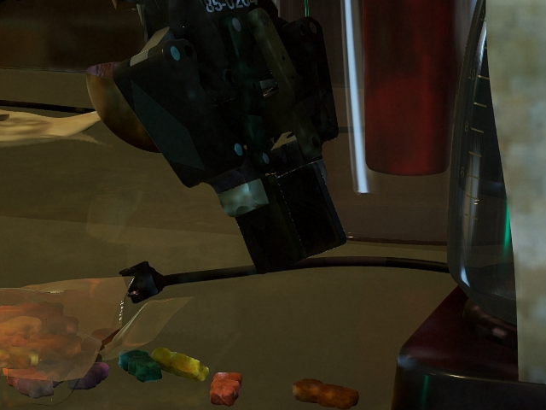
The beige napkin located at <19, 130> is it farther from camera than the black power cord located at <145, 278>? Return a boolean.
true

What's the distance between the orange gummy bear located at <227, 385> and the beige napkin located at <19, 130>? (in inches)
27.3

what is distance of the yellow gummy bear located at <165, 360> to the camera
(in inches)
32.1

